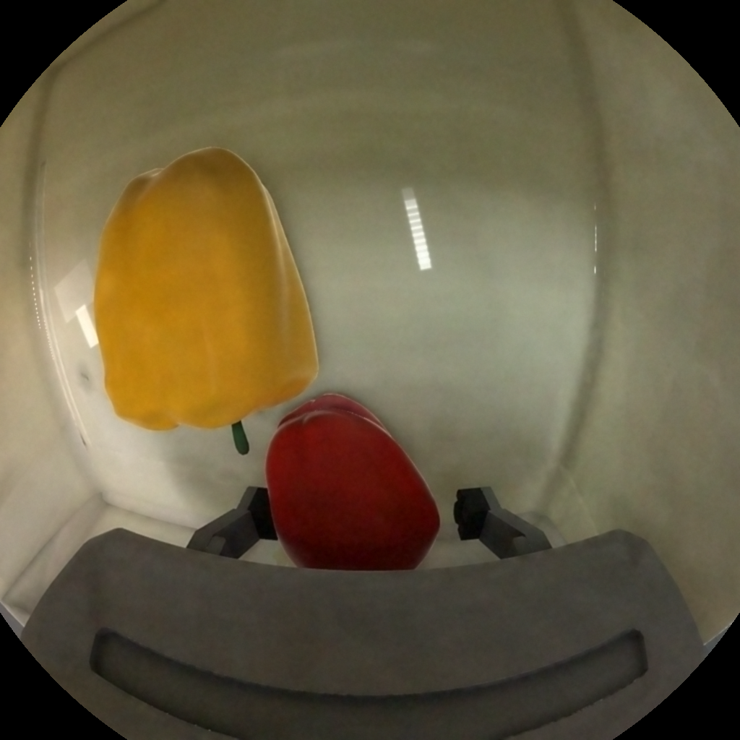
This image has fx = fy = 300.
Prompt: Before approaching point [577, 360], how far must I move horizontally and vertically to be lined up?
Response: Right 0.10 m; up 0.06 m.

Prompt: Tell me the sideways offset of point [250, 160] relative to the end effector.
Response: Left 0.05 m.

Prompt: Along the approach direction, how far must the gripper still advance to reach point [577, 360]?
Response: 0.02 m.

